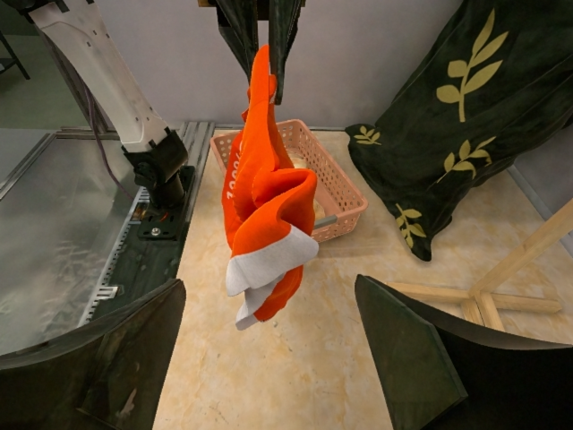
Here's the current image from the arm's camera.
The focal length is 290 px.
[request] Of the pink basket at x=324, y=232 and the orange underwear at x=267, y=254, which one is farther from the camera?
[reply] The pink basket.
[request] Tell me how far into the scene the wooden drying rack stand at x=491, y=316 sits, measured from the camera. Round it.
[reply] 0.40m.
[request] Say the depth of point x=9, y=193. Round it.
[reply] 0.65m.
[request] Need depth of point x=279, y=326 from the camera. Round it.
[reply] 0.43m.
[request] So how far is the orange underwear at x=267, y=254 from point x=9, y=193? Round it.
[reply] 0.81m.
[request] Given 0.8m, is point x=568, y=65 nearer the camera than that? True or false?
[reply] True.
